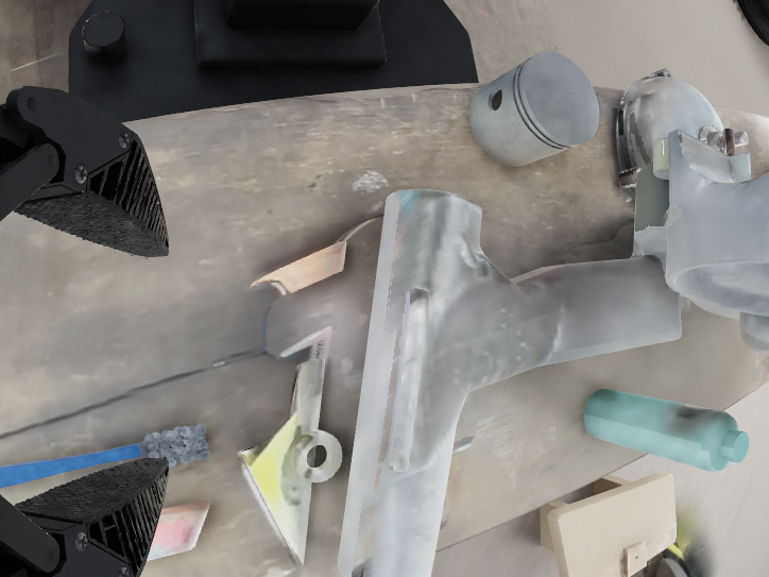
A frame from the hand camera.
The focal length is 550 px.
Question: How far does the peach angular scrap located at <306, 266> lie from the point of view of this shot? Give it in mm.
Answer: 282 millimeters.

Question: Grasp planning: width of the ring? Give it in mm.
Answer: Around 28 millimeters across.

